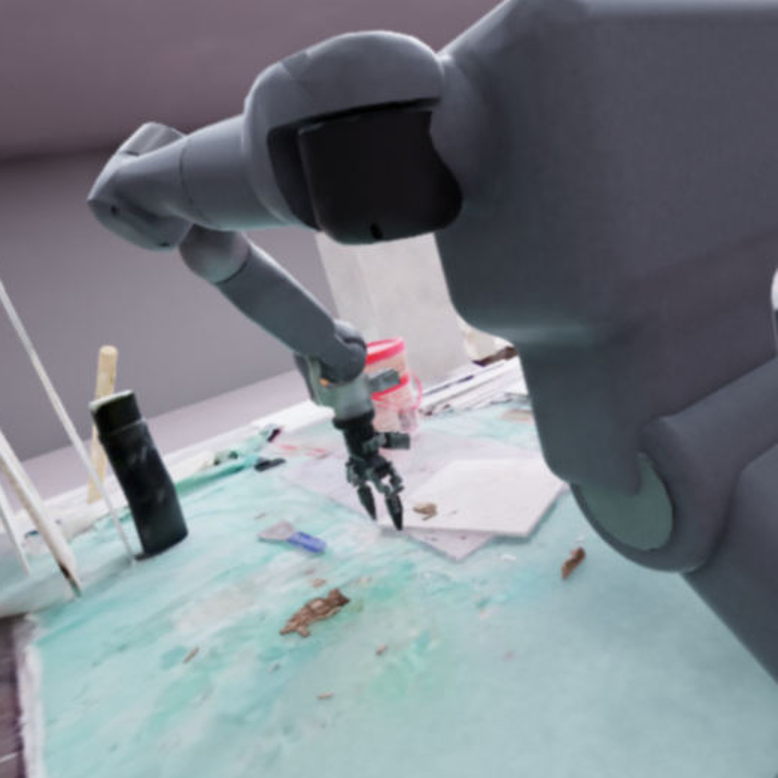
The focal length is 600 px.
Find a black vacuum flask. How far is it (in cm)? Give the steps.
Pixel: (152, 501)
Edges: (109, 396), (170, 546)
Size in pixels = √((170 − 109)² + (546 − 396)²) = 162 px
Physical size ≈ 33.4 cm
Depth = focal length × physical size ÷ size in pixels = 600 × 33.4 ÷ 162 = 123.7 cm
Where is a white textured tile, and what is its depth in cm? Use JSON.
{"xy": [477, 483], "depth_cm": 112.6}
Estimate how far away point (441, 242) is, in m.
0.482
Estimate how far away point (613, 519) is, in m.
0.503
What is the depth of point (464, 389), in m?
1.792
